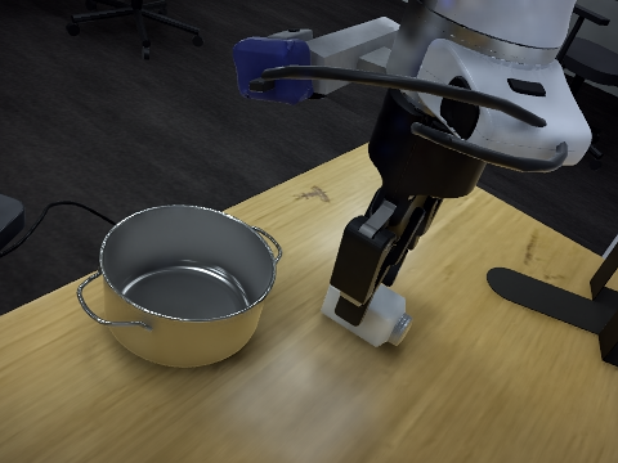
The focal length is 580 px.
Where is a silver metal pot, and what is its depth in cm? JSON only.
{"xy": [220, 279], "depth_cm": 47.1}
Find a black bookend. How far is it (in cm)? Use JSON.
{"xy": [527, 291], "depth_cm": 56.2}
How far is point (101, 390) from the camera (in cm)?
36.9
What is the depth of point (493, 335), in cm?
50.3
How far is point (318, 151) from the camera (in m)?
2.412
